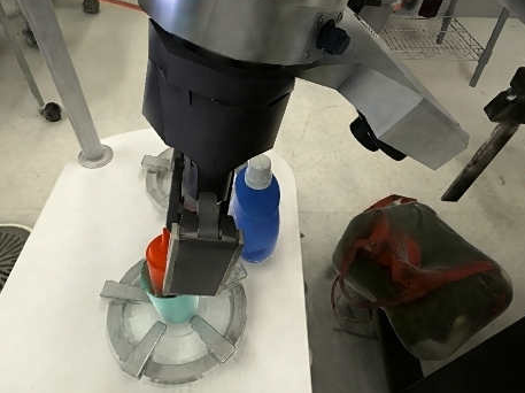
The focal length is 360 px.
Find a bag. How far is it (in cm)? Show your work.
Location: (380, 263)
Edges: (345, 228), (473, 335)
Span in the image = √((473 - 345)² + (335 - 228)²) = 167 px
Real span ≈ 29.8 cm
Depth = focal length × real span / span in the image = 360 × 29.8 / 167 = 64.2 cm
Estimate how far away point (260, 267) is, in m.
0.389
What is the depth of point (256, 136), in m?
0.171
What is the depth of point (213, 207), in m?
0.178
